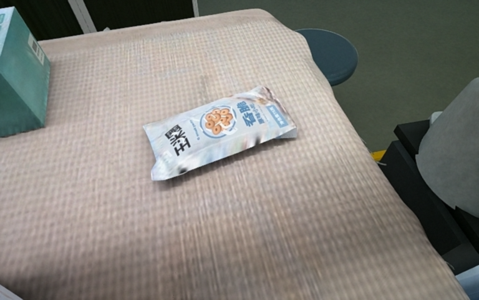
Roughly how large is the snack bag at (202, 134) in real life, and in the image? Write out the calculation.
Physical size ≈ 17.8 cm
Edge pixels: (153, 151), (285, 108)
Size in the image = √((285 - 153)² + (151 - 108)²) = 139 px
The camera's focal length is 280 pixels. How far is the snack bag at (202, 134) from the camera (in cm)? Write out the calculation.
Distance from the camera = focal length × physical size / size in the image = 280 × 17.8 / 139 = 35.9 cm
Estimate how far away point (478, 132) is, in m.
0.27
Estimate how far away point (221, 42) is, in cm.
52.7
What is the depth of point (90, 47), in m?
0.53
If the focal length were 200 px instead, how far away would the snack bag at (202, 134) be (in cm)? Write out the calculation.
Distance from the camera = focal length × physical size / size in the image = 200 × 17.8 / 139 = 25.6 cm
